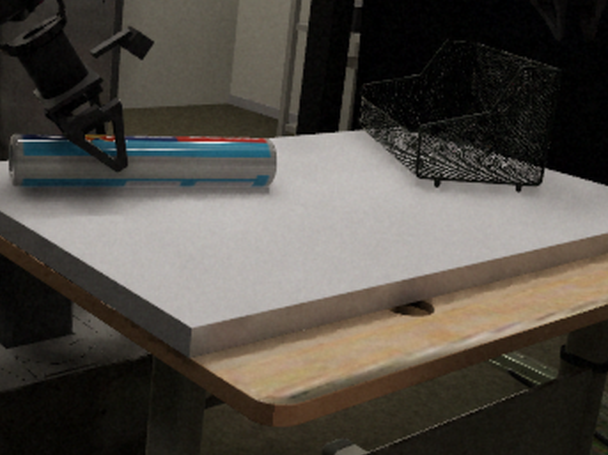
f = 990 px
What's the depth to the surface at 445,450?
1160 mm

Depth estimate for the surface at 412,185, please.
1259 mm

closer to camera: the white rectangular slab near 371,245 or the black wire mesh basket near 518,177?
the white rectangular slab

Could you work out the distance between the white rectangular slab near 371,245 and the black wire mesh basket near 518,177?
352 mm

For the surface at 29,192 and the surface at 410,377, whose distance to the camera is larger?
the surface at 29,192

what depth is the surface at 502,321 at
918 mm

How far from the camera would you say the surface at 479,202 is?
1212 mm

The surface at 561,183: more than 2900 mm from the lens or not? Yes or no?
no

